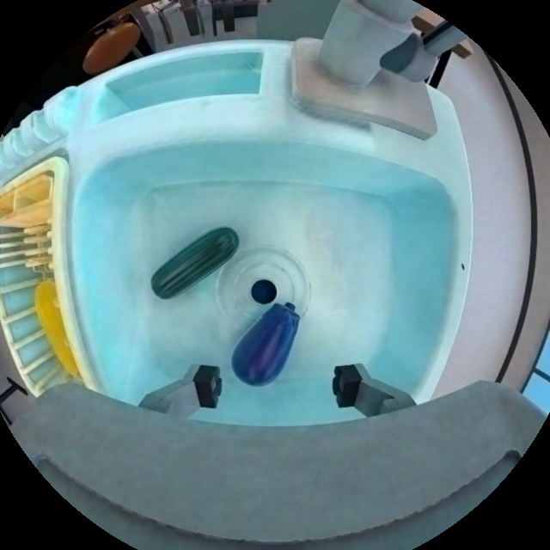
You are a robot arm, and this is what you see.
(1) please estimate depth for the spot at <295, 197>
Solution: 13.6 centimeters
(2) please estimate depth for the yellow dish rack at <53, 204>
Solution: 6.1 centimeters
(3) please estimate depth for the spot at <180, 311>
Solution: 14.4 centimeters
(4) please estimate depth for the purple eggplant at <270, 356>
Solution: 11.9 centimeters
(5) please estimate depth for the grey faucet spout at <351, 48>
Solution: 4.2 centimeters
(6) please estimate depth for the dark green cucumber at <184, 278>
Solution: 11.6 centimeters
